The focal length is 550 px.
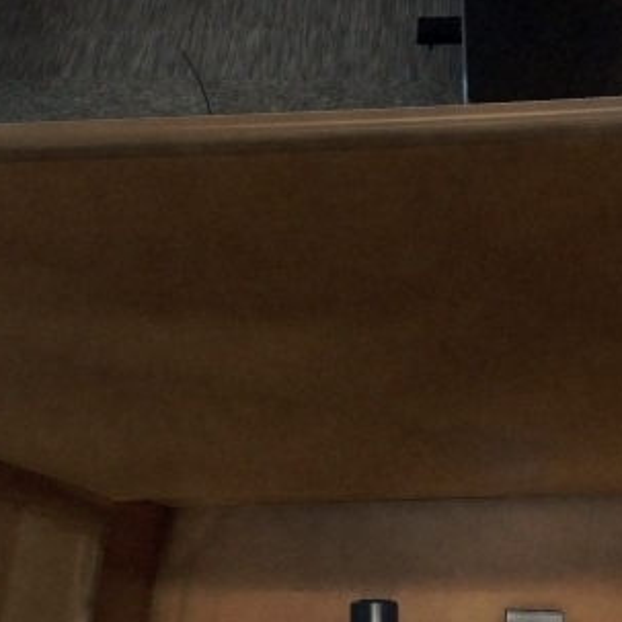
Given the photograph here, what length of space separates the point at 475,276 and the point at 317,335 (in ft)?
0.11

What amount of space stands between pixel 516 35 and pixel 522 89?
0.05 metres

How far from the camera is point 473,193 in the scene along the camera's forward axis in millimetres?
70

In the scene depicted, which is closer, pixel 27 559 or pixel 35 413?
pixel 35 413

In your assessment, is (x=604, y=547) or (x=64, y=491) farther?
(x=604, y=547)

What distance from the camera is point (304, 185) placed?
0.07m

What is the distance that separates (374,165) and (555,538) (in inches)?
10.26

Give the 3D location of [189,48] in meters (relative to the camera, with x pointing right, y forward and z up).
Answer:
(-0.309, 1.639, 0.689)

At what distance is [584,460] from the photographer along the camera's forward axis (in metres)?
0.17

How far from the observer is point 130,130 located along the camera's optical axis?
6.9 cm

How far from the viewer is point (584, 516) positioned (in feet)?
0.85

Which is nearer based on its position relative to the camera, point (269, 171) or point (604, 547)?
point (269, 171)

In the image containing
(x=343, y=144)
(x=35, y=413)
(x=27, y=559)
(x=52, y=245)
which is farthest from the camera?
(x=27, y=559)

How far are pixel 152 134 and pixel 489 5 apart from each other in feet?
1.36

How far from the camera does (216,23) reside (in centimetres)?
167.3

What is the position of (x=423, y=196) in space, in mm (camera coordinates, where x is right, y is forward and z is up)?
(15, 71, 14)

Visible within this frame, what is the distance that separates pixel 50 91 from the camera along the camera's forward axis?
5.336 ft

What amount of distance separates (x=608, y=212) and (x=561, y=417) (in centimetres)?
8.2

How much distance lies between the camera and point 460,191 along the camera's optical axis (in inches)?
2.75

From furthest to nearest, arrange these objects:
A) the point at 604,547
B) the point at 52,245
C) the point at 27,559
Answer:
the point at 604,547 > the point at 27,559 > the point at 52,245

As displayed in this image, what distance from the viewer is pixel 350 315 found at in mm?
97

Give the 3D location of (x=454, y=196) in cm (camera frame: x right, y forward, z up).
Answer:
(1.9, 7.1, 1.4)

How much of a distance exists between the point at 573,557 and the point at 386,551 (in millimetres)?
96
